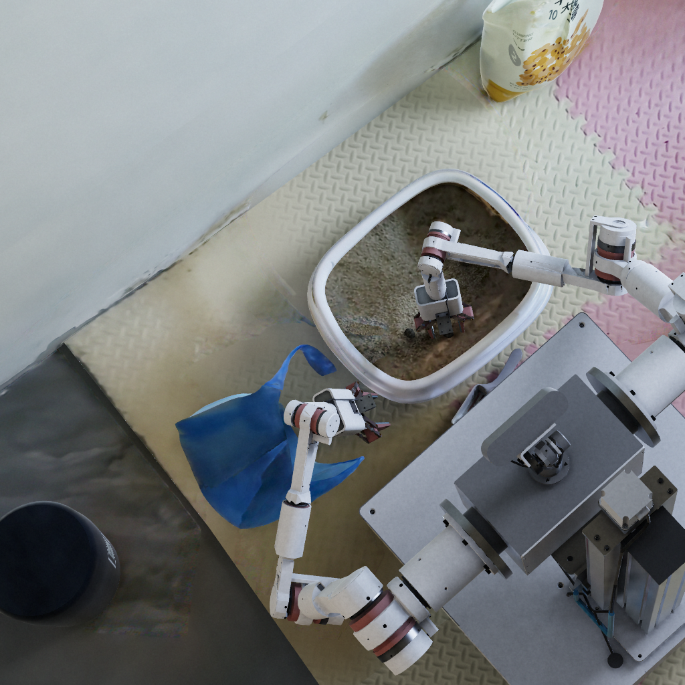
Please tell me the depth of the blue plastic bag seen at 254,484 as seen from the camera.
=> 4.38 m
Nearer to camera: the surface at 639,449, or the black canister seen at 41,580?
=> the surface at 639,449
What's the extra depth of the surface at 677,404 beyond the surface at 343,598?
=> 0.79 m
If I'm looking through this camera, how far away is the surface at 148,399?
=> 4.53 m
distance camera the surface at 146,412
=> 4.52 m
